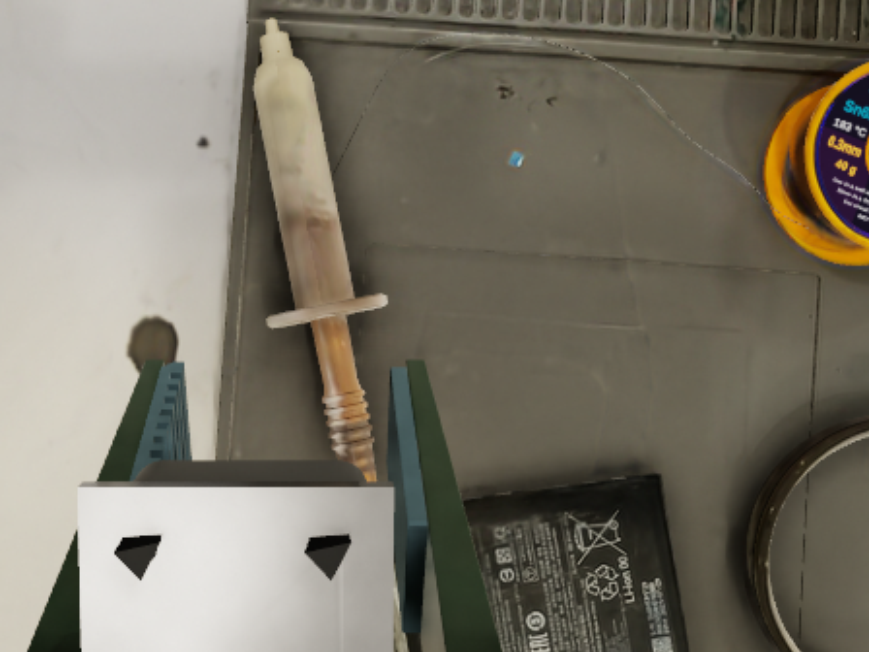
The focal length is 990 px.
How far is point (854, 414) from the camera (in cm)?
29.7
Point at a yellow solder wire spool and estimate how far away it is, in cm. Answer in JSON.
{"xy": [840, 181], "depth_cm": 27.0}
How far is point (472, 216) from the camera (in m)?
0.300
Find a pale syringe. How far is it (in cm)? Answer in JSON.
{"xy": [284, 148], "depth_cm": 28.3}
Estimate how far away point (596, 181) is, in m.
0.299
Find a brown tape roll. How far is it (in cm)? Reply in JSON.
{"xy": [772, 633], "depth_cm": 28.4}
